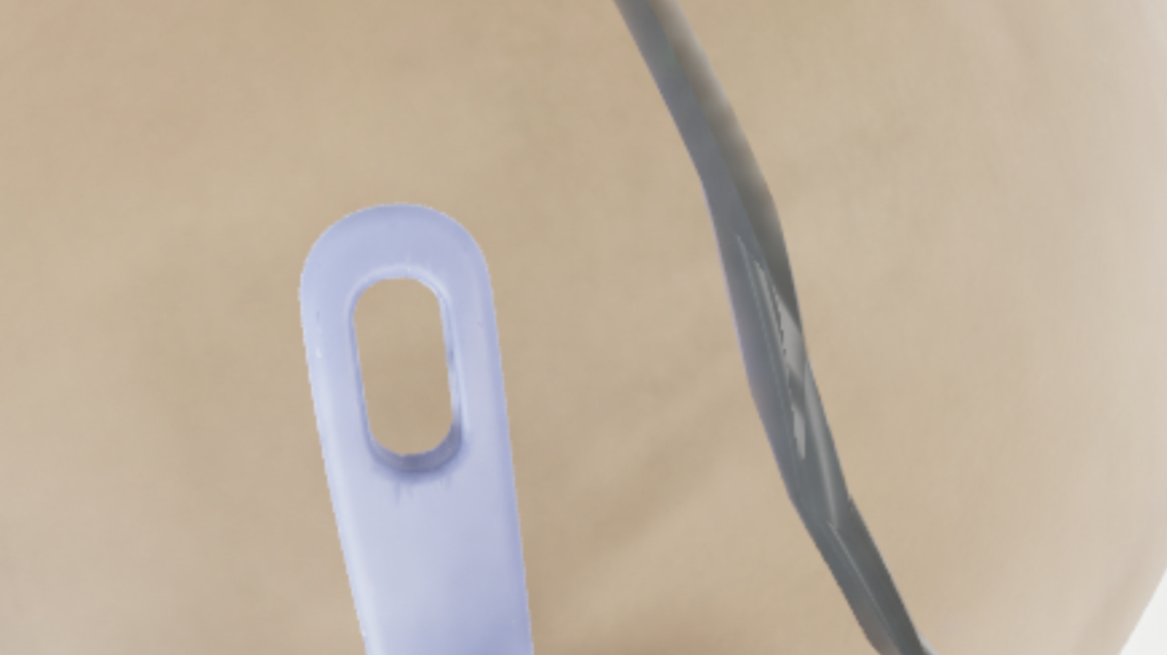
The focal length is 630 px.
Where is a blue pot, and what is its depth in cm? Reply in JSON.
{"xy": [427, 626], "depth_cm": 9.4}
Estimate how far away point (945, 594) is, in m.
0.252
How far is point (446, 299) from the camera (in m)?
0.093
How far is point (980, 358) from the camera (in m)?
0.243
